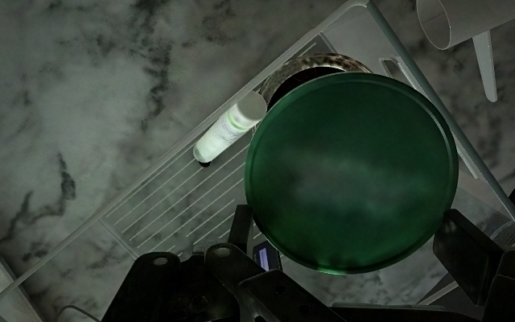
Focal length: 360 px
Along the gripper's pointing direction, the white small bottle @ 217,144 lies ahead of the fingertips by 8 cm.
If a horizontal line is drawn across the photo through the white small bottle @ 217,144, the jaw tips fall below it.
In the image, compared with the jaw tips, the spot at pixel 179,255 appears lower.
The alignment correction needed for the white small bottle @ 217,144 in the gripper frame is 7 cm left and 1 cm up.
